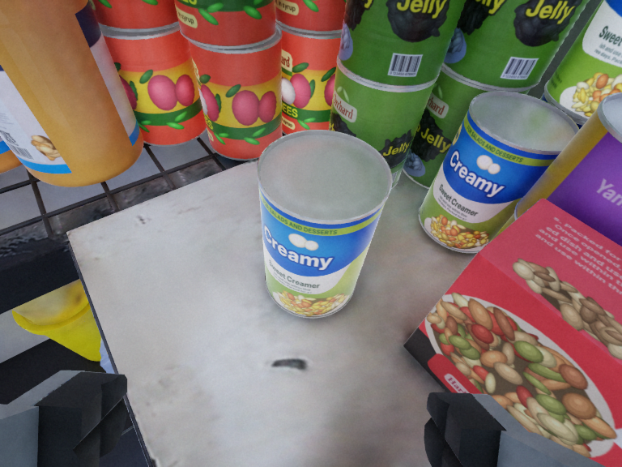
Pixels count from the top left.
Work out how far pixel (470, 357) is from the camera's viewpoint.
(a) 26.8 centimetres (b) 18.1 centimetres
(b)
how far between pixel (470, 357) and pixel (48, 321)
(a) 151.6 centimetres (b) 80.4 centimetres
(b)
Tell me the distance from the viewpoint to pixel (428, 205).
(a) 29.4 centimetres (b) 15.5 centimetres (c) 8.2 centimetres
(a)
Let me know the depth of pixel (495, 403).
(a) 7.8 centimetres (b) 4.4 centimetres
(a)
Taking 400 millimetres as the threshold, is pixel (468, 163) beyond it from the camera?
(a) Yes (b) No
(b)
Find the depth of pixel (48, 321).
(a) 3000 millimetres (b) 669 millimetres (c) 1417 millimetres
(b)
